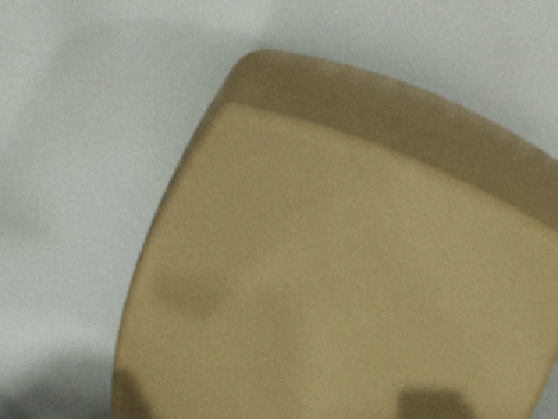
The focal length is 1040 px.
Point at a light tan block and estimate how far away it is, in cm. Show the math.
Position in the image: (400, 274)
Edge pixels: (150, 224), (546, 383)
Span in the image = sqrt((546 - 150)^2 + (383 - 224)^2) = 427 px
True span: about 4.9 cm
Depth = focal length * true span / span in the image = 1040 * 4.9 / 427 = 11.9 cm
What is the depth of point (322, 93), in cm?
12.3
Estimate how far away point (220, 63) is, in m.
0.17
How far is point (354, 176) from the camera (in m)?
0.11
